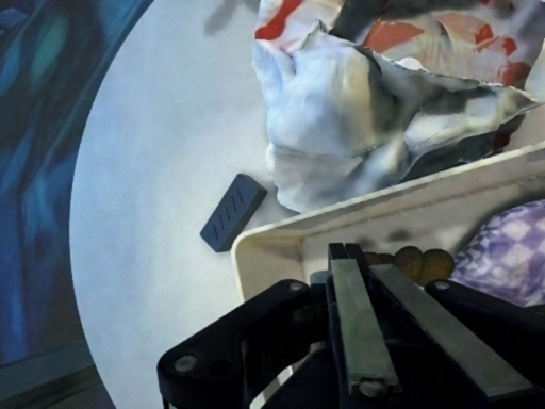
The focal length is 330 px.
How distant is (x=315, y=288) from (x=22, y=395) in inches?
34.40

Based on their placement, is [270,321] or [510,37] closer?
[270,321]

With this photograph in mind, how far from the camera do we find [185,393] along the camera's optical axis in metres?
0.078

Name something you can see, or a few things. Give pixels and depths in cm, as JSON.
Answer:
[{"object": "dark grey block", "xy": [248, 189], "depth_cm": 49.7}]

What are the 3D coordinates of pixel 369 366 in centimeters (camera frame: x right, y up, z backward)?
(2.1, -3.5, -7.0)

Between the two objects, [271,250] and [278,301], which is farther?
[271,250]

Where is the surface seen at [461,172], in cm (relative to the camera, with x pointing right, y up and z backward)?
(14.7, 2.5, -25.4)

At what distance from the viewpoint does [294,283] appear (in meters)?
0.119

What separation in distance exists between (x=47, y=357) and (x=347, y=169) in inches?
38.33

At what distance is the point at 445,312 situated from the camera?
8.8 centimetres

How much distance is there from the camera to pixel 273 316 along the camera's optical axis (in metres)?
0.104

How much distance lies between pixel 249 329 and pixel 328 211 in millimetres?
212

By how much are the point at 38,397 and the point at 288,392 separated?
36.12 inches

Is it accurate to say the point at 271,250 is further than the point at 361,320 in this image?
Yes

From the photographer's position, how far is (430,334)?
0.261 ft

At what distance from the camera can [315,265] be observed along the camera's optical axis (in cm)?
47.0

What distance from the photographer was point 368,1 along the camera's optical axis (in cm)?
45.6

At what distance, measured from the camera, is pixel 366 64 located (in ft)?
0.812
